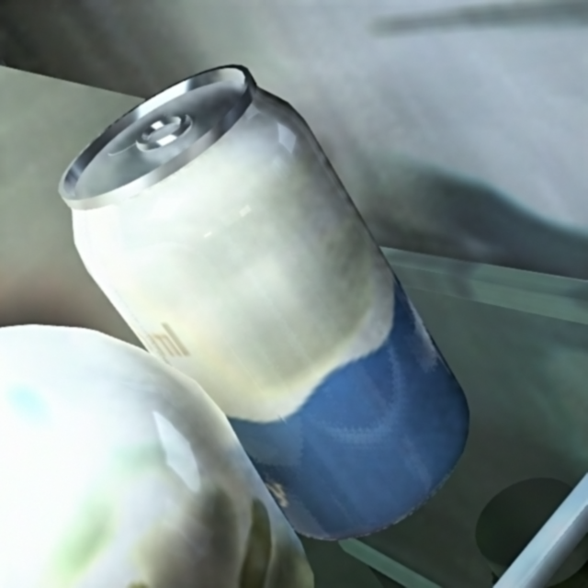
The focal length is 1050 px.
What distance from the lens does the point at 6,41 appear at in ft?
1.890

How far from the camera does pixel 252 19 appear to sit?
372 mm

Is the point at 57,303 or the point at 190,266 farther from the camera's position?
the point at 57,303

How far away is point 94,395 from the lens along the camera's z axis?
194 millimetres

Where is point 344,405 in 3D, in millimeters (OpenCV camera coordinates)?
(13, 28, 259)

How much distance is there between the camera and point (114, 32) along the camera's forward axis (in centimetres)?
46.5

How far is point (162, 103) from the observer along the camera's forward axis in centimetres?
27.6

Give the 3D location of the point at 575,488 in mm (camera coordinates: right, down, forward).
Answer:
(69, 47, 255)

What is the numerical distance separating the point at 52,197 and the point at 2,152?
0.021m

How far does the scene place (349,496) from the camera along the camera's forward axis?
0.892 feet

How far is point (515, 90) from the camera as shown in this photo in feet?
0.969

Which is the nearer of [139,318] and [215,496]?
[215,496]

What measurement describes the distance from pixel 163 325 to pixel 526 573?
4.04 inches

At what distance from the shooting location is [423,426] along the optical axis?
0.273 meters

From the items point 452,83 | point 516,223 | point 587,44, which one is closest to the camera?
point 587,44

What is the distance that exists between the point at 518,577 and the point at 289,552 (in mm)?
61
